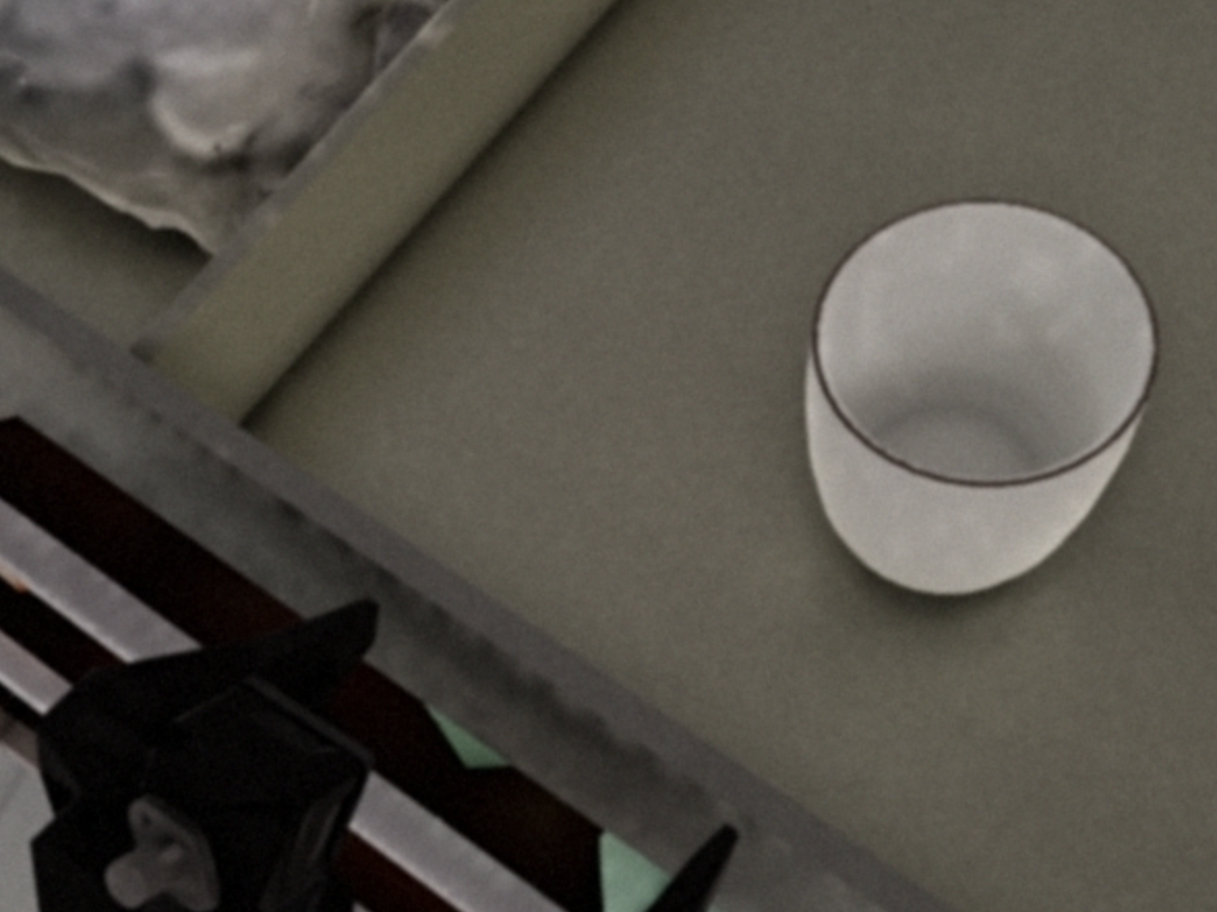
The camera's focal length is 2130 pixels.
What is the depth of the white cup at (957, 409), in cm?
51.8
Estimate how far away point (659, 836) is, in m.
0.529
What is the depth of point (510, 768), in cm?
80.5
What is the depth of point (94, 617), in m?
0.855
